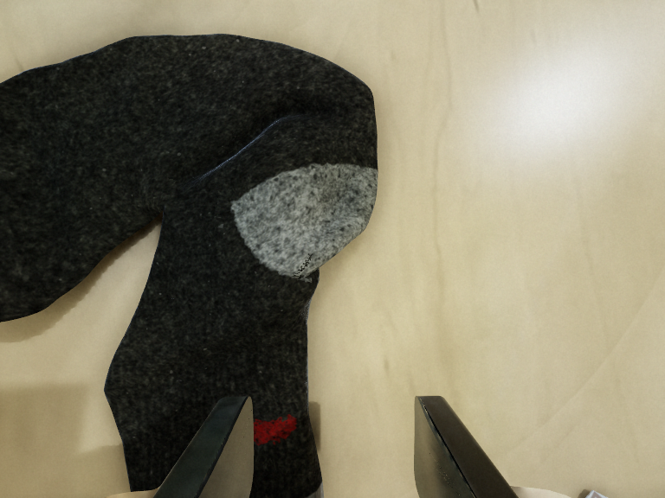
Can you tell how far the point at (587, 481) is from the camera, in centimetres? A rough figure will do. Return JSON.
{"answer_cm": 12}
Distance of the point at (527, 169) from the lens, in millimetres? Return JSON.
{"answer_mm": 118}
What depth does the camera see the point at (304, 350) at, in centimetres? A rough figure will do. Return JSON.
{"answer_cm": 11}
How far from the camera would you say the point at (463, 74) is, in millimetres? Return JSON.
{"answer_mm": 119}
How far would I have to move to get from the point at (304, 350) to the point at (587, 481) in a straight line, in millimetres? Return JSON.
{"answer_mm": 116}
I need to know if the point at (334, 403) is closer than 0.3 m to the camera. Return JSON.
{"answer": true}
